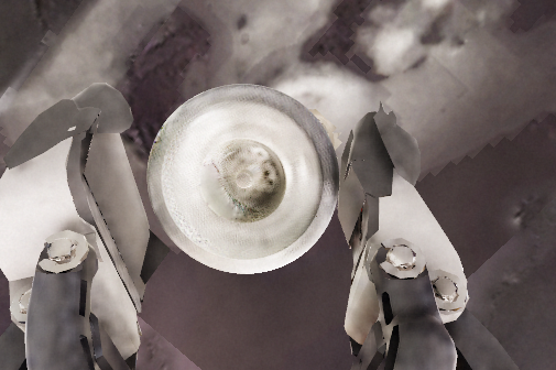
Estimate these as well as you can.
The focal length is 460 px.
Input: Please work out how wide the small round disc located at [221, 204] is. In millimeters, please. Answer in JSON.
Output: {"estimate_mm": 55}
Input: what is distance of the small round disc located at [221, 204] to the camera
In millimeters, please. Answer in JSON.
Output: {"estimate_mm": 144}
